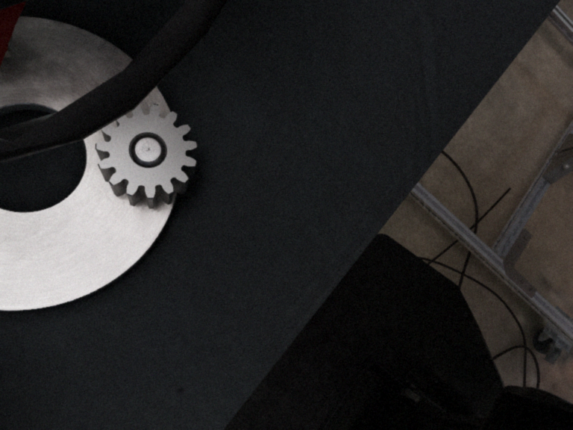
For this photo, is pixel column 332, row 293 or pixel column 215, row 33 closer to the camera? Use a full sentence.
=> In this photo, of pixel column 332, row 293 and pixel column 215, row 33, the one closer to the camera is pixel column 215, row 33.
For this photo, is pixel column 358, row 327 or pixel column 450, row 231 closer to the camera? Use a full sentence.
=> In this photo, of pixel column 358, row 327 and pixel column 450, row 231, the one closer to the camera is pixel column 358, row 327.
For this photo, is pixel column 453, row 6 or pixel column 229, row 225 closer to the camera? Use a full sentence.
=> In this photo, of pixel column 453, row 6 and pixel column 229, row 225, the one closer to the camera is pixel column 229, row 225.
Can you estimate how far pixel column 215, row 33 is from pixel column 332, row 293? Use a full sentence.
=> distance from pixel column 332, row 293 to pixel column 215, row 33 is roughly 657 mm
What distance is pixel column 483, row 186 from the camera at? Use a full sentence.
=> Relative to the camera, pixel column 483, row 186 sits at a depth of 1353 mm.
How far off is pixel column 453, row 6 from pixel column 358, row 327? Use a full sentence.
=> As the crow flies, pixel column 358, row 327 to pixel column 453, row 6 is 650 mm.
